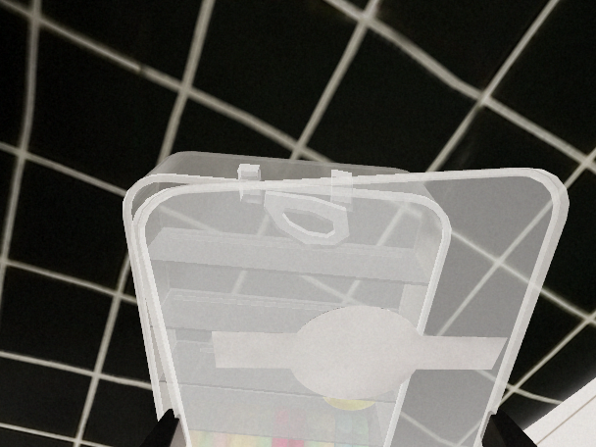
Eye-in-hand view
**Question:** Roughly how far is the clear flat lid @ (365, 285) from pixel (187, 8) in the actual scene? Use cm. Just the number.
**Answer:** 7.2

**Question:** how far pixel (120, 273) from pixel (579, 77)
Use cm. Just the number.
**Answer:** 13.6

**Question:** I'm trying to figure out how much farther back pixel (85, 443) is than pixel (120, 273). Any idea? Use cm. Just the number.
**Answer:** 3.2

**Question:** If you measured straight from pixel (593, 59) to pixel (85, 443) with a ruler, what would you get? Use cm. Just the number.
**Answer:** 20.5

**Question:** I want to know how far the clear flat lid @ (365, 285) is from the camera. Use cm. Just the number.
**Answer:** 8.9

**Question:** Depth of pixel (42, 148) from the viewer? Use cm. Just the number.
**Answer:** 11.2

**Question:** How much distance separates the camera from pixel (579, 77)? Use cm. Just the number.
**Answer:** 9.8

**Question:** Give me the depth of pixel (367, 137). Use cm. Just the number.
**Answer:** 11.0

